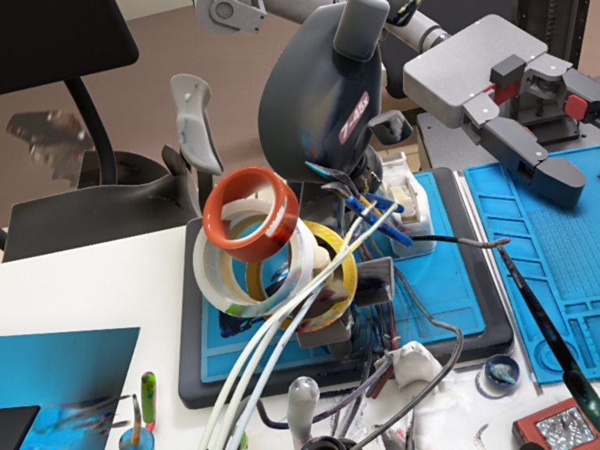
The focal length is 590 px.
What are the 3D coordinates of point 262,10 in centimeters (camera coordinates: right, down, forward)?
(-5.0, -28.7, 78.8)

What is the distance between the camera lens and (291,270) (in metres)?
0.468

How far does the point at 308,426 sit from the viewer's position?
45.2 cm

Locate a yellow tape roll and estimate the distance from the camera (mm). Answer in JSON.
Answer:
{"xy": [308, 323], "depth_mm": 520}

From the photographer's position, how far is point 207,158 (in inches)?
41.72

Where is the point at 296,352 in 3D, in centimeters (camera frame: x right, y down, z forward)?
(-0.4, 14.0, 64.3)

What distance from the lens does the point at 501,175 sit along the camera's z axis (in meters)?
0.781

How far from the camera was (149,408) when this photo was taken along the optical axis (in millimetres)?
486

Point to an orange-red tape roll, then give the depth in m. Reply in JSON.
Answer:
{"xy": [276, 220], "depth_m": 0.447}

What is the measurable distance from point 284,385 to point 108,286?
307mm

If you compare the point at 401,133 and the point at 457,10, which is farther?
the point at 457,10

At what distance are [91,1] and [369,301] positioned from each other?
3.349 feet

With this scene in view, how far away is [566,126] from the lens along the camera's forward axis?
1.385 metres

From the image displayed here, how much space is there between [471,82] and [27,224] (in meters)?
1.061

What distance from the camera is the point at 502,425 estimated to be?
57.9 cm

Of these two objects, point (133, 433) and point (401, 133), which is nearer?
point (133, 433)

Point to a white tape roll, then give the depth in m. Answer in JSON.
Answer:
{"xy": [303, 269], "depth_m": 0.470}

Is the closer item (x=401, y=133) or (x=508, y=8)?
(x=401, y=133)

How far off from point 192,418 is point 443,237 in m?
0.337

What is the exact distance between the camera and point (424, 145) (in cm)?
150.5
